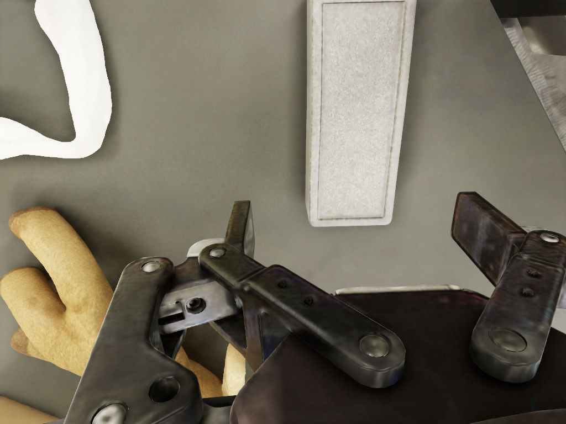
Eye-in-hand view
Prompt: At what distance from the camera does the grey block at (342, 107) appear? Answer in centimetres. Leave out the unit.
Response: 19.9

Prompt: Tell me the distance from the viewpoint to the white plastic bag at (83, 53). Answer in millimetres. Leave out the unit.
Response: 199

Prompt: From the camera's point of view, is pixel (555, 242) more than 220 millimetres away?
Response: No

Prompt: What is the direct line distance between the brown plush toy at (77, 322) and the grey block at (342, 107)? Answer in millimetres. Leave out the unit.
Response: 188

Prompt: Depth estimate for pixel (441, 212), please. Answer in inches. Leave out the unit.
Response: 10.2

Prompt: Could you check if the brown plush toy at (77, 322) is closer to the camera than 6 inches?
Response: No

